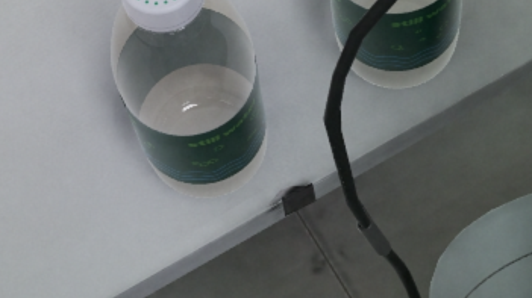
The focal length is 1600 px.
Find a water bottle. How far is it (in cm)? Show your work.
Location: (179, 109)
Endpoints: (127, 112), (259, 74)
Apparent size = √((259 - 127)² + (112 - 74)²) = 137 px
Physical size ≈ 5.9 cm
Depth = focal length · physical size / apparent size = 1600 · 5.9 / 137 = 68.9 cm
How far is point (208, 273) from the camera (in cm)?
130.1
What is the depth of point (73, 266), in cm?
76.1
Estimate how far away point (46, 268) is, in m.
0.762
